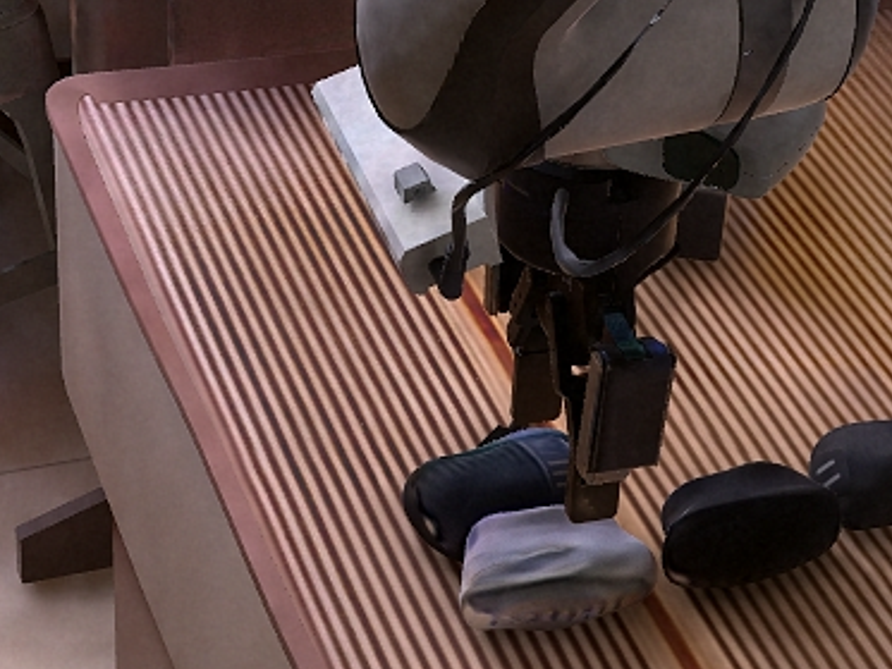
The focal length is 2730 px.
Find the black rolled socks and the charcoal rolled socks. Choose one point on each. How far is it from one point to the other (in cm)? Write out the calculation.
Black rolled socks: pixel (709, 548), depth ≈ 121.0 cm
Charcoal rolled socks: pixel (847, 462), depth ≈ 125.5 cm
Gap across the image ≈ 7.8 cm
Depth gap = 125.5 - 121.0 = 4.5 cm
Straight-line distance = √(gap across the image² + depth gap²) = √(7.8² + 4.5²) = 9.0 cm
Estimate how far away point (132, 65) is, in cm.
194.7
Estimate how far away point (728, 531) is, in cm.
121.1
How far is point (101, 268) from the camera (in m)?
1.509
